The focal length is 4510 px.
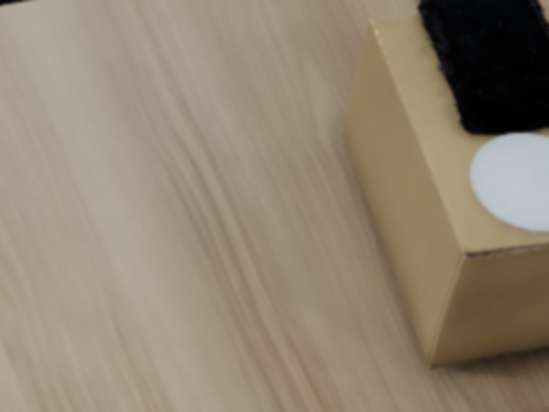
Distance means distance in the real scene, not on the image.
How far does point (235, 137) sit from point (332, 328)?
0.146 m

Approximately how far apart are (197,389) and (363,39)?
0.950 ft

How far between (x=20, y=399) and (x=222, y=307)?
0.137 m

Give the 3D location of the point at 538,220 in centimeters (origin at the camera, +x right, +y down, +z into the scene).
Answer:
(14.8, 0.8, 253.1)

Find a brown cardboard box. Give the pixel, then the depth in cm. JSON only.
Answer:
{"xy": [453, 260], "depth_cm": 252.3}

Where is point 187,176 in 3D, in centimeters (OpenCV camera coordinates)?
(-5.1, -1.8, 265.1)

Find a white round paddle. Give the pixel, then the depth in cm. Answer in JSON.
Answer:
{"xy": [544, 201], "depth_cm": 254.1}

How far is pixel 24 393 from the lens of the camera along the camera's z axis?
253.7 centimetres

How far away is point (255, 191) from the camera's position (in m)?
2.651

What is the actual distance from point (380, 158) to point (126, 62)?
0.178 meters

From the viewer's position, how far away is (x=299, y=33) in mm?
2731

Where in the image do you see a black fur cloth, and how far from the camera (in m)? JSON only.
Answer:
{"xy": [484, 74], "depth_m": 2.585}

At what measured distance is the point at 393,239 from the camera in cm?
261.9

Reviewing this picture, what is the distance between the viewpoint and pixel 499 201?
2.536m

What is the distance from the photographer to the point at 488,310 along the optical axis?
2.558m

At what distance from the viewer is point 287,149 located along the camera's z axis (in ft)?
8.773

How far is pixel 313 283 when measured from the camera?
261.4 cm
